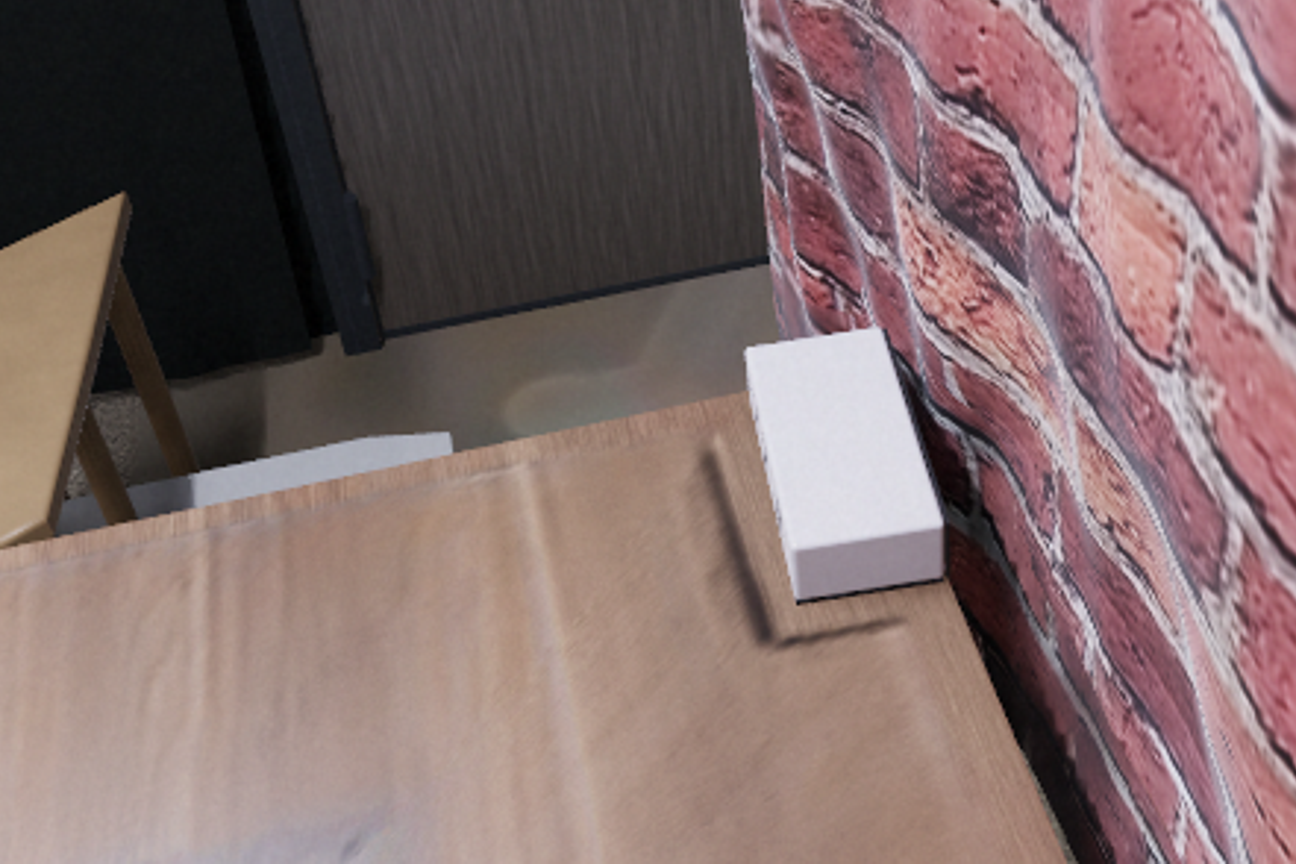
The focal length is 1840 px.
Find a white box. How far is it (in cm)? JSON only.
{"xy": [806, 392], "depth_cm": 91.6}
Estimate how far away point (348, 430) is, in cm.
226.0
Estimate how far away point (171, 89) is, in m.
2.077
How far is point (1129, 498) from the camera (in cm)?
69.2
